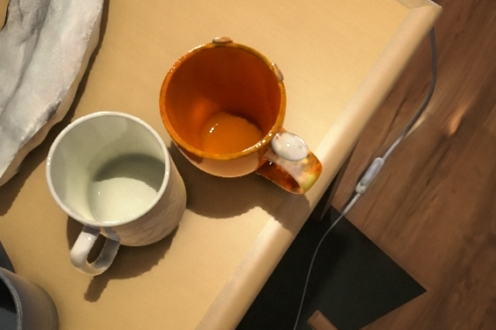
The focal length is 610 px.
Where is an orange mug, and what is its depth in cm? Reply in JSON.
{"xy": [205, 98], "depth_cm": 47.8}
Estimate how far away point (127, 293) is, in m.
0.470
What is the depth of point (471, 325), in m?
1.265
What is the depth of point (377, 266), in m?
1.268
